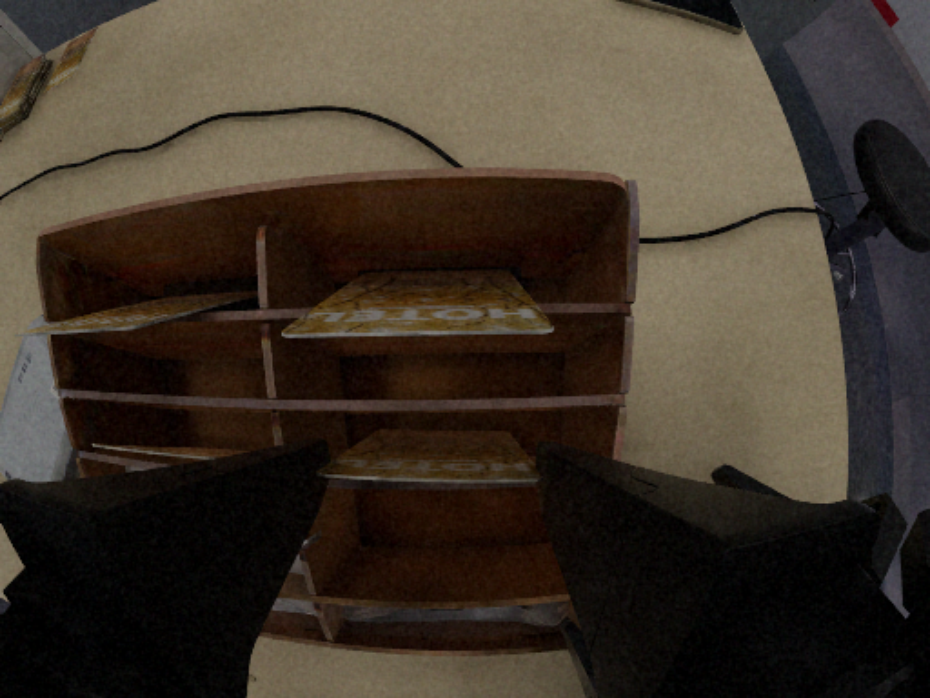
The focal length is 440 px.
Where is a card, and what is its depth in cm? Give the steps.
Position in the image: (387, 453)
Endpoints: (340, 454), (530, 458)
Span in pixels = √((530 − 340)² + (458 − 454)²) = 190 px
True span ≈ 5.4 cm
Distance = focal length × true span ÷ span in pixels = 440 × 5.4 ÷ 190 = 12.5 cm
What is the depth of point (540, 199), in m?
0.111
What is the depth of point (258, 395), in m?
0.188
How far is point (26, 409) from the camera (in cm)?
19.3
